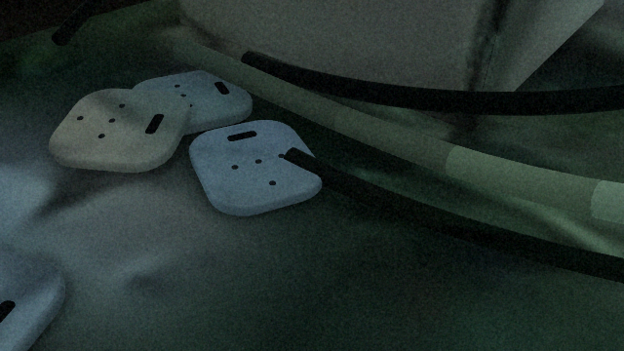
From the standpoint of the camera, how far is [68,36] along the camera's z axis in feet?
0.639

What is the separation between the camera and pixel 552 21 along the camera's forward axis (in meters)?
0.189

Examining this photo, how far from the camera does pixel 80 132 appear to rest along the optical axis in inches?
5.66

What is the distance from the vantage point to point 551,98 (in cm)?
11.4

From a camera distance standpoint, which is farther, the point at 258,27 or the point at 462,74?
the point at 258,27

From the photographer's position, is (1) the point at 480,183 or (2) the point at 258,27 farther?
(2) the point at 258,27

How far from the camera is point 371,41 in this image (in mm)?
168

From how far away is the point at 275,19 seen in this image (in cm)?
18.7

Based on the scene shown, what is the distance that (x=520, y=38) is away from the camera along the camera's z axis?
6.44 inches

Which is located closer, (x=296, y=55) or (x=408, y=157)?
(x=408, y=157)

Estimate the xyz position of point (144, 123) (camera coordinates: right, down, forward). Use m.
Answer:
(-0.048, -0.015, 0.145)

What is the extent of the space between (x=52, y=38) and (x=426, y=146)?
150 millimetres

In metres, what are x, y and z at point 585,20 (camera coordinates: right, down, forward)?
(0.130, -0.073, 0.241)

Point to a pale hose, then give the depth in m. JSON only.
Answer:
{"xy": [478, 171], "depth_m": 0.120}

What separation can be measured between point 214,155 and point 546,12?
12.6 cm

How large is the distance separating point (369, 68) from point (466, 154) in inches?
2.43

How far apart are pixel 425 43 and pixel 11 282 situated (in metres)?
0.127

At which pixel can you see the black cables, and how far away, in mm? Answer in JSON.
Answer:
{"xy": [526, 100], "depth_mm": 116}

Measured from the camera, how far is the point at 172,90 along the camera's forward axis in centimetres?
16.7

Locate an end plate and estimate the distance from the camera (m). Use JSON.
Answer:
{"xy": [146, 139], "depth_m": 0.140}
